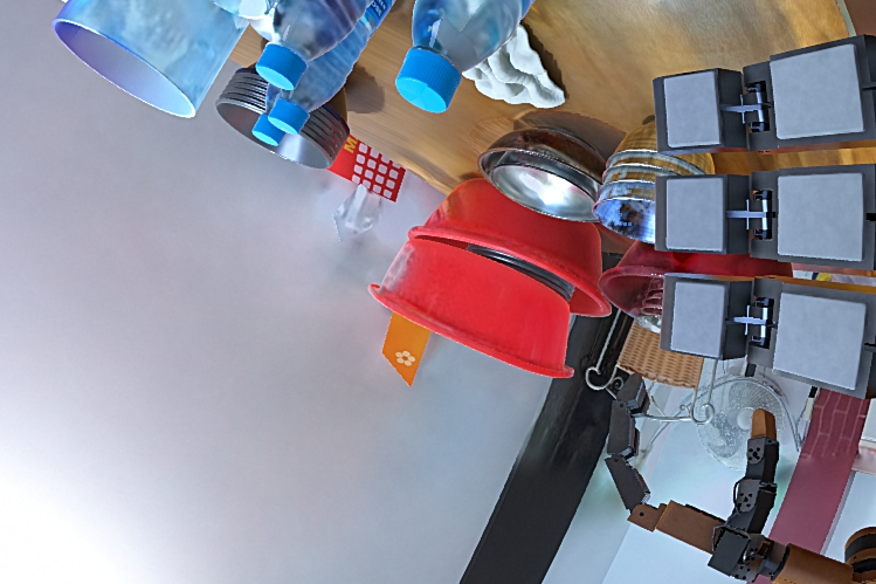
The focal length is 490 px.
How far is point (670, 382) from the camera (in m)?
1.29
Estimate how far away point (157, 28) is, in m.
0.27
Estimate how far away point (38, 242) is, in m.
0.84
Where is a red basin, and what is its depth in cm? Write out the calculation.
Position in the image: (526, 308)
Opposite edges: (390, 265), (567, 340)
Size in the image = √((567 - 390)² + (340 - 265)²) = 192 px
Actual size ≈ 32.0 cm
Distance from the camera = focal length · actual size / size in the image = 490 · 32.0 / 192 = 81.7 cm
